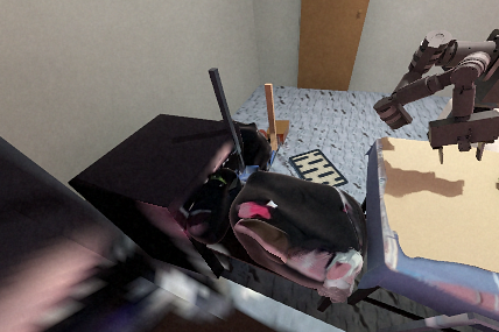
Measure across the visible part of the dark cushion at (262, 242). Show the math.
Real size ≈ 19.2 cm
Endpoints: (234, 229), (287, 255)
Apparent size = √((287 − 234)² + (255 − 229)²) = 59 px
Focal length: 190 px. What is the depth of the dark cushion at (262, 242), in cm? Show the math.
Distance from the camera = focal length × real size / apparent size = 190 × 19.2 / 59 = 61.8 cm
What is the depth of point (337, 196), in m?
0.86
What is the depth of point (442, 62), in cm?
77.7
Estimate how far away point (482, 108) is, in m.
1.02
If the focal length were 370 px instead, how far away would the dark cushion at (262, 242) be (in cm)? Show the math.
Distance from the camera = focal length × real size / apparent size = 370 × 19.2 / 59 = 120.4 cm
